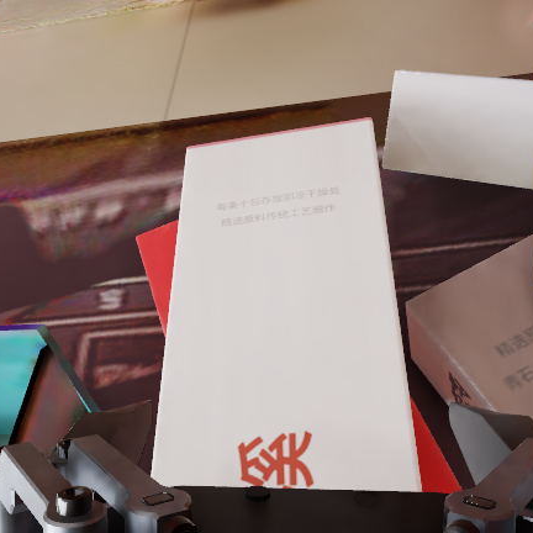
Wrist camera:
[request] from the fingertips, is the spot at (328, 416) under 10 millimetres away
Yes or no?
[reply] no
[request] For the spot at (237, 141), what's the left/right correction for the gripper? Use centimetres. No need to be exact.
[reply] left 3 centimetres
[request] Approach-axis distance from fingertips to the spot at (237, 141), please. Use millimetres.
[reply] 133 millimetres
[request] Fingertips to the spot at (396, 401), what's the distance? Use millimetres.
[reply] 39 millimetres
